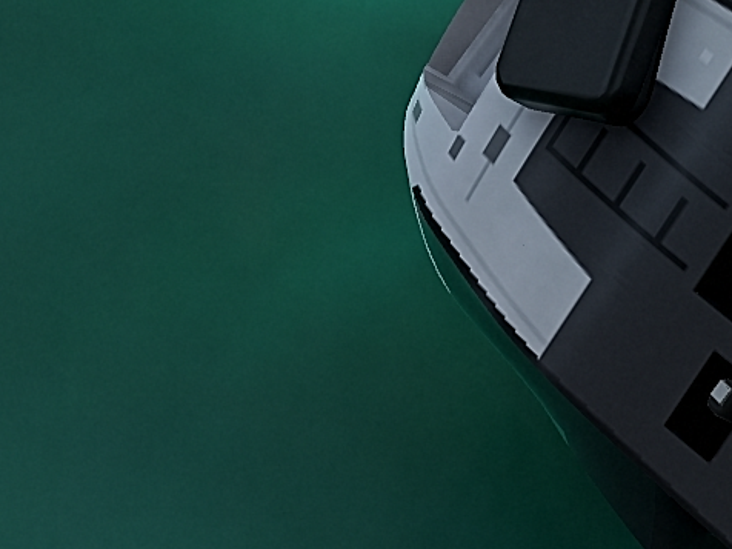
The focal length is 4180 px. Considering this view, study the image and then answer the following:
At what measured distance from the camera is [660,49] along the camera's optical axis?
0.515 metres

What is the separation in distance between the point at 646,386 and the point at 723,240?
0.021 metres

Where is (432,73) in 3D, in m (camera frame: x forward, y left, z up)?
(0.569, -0.009, 0.027)

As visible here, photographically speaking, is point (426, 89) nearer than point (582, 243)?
No

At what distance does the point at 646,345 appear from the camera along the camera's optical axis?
0.513m

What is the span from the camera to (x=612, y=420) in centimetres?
51.6

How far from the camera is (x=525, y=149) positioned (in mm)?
527

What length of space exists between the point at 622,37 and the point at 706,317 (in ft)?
0.117

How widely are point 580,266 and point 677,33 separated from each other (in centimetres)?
3.1

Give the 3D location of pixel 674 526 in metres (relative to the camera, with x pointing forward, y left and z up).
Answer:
(0.527, -0.039, -0.032)

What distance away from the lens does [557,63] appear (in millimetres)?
518

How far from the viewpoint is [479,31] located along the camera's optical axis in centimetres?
57.2

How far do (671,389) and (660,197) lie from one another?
0.077 ft

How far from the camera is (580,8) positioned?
518 mm

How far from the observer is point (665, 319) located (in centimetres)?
51.2

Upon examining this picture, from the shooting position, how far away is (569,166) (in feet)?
1.709

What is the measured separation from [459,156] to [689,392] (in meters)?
0.047

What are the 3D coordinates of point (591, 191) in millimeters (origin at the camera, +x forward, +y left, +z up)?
(518, -28, 10)

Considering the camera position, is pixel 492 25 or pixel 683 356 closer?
pixel 683 356
